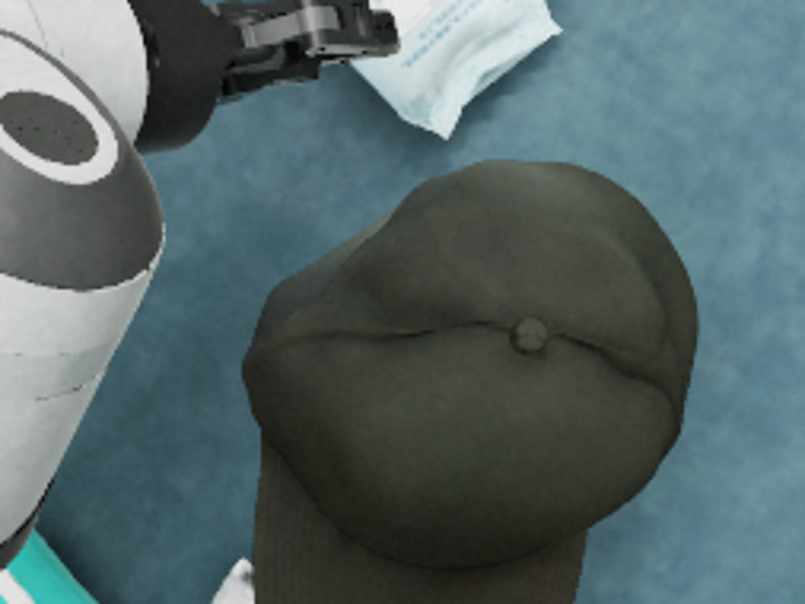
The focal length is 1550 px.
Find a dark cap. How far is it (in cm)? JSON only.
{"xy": [456, 433], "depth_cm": 56.5}
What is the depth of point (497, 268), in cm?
59.3
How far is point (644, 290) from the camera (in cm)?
60.7
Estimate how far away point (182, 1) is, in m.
0.61
